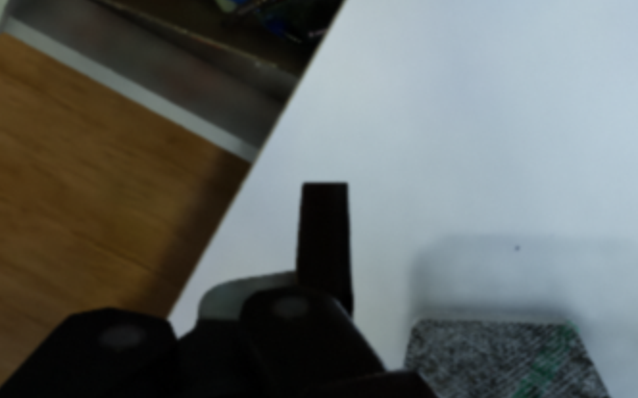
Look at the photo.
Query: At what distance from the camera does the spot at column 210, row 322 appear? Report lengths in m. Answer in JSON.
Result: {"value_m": 0.132}
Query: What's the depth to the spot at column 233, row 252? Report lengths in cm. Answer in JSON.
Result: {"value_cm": 48.4}
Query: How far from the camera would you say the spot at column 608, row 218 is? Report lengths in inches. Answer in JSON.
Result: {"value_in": 18.1}
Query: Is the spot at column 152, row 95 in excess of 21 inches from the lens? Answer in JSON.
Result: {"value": true}
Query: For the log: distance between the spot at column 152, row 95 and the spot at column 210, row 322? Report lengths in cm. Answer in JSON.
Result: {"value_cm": 63.6}
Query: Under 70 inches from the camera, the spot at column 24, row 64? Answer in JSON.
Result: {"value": true}
